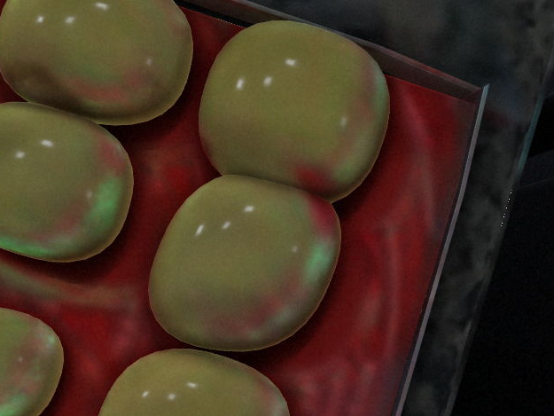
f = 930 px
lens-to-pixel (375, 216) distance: 270 millimetres
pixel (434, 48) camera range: 280 millimetres
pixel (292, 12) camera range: 278 millimetres
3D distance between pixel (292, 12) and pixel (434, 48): 44 millimetres
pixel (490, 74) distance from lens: 281 millimetres
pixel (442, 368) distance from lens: 273 millimetres
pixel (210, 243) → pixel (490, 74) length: 102 millimetres
